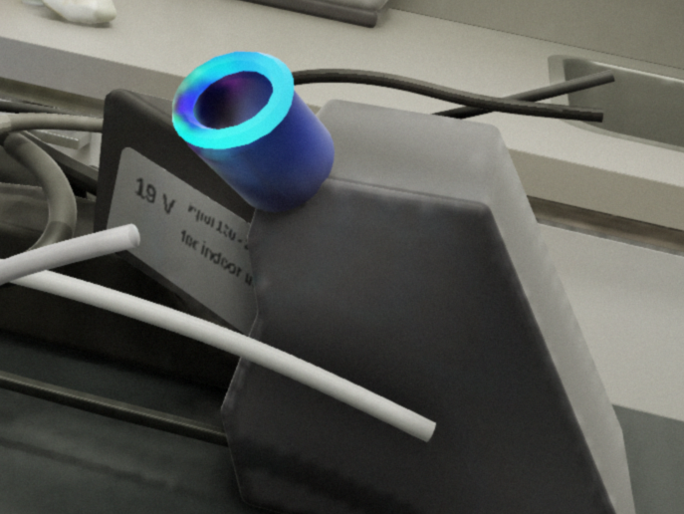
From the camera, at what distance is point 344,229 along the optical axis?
0.345 meters

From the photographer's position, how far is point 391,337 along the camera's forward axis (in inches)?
13.87

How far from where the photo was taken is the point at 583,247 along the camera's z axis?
1.068 meters

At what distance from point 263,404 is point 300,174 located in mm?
70

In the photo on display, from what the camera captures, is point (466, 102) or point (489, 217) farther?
point (466, 102)

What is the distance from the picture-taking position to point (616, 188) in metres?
1.033

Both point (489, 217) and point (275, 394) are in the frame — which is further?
point (275, 394)

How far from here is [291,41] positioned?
128.4cm

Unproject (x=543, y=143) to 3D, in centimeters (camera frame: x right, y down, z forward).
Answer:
(16.5, -9.3, 107.1)

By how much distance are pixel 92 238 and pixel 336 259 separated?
10.3cm

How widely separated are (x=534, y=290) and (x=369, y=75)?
119 mm

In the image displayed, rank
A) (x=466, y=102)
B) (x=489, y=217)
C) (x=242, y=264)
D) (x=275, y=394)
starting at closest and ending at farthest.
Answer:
(x=489, y=217) → (x=275, y=394) → (x=242, y=264) → (x=466, y=102)

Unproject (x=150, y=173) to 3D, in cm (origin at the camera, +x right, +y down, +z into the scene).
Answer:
(-5.8, -2.5, 38.8)

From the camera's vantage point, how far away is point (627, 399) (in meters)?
1.104

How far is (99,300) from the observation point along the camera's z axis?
0.315 metres

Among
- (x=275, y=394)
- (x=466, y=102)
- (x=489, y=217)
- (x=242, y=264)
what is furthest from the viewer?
(x=466, y=102)

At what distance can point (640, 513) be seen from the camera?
1.395 feet

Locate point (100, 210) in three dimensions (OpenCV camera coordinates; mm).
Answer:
(-74, -14, 393)

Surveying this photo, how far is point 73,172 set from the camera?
0.463 metres

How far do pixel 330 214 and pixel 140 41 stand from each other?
0.842 m

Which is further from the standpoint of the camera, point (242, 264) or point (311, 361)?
point (242, 264)

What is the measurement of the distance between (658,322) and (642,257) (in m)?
0.057

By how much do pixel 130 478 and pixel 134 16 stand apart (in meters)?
0.935
